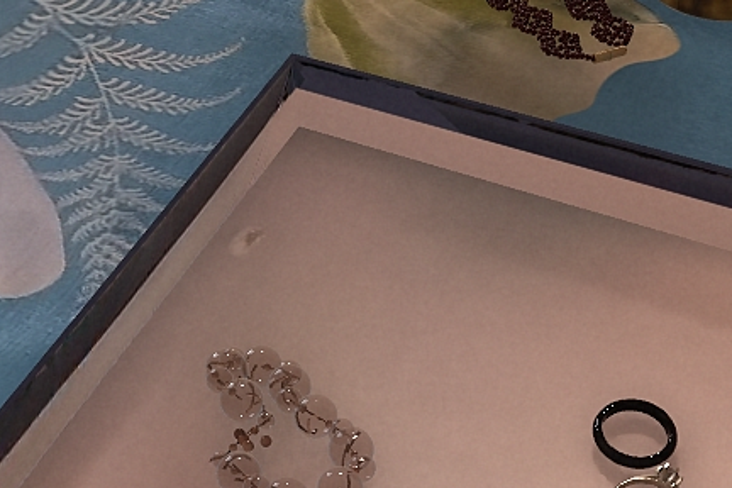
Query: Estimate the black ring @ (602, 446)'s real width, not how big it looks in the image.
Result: around 2.2 cm
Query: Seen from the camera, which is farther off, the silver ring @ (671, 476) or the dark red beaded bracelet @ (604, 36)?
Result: the dark red beaded bracelet
